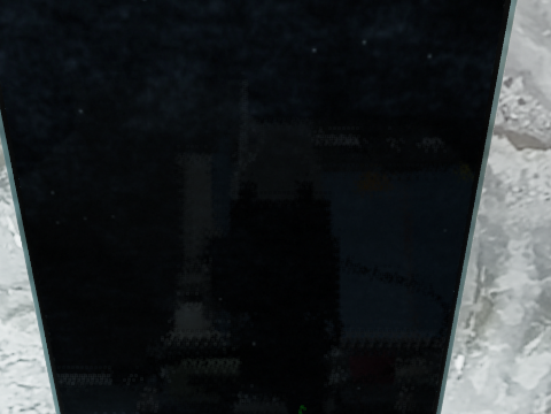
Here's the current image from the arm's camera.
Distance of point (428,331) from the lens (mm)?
138 mm
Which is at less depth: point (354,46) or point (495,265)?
point (354,46)
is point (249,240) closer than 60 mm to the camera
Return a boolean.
false
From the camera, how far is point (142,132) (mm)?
116 mm
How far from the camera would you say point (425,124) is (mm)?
116 mm
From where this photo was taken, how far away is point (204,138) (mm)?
117 mm
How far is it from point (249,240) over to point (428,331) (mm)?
36 mm
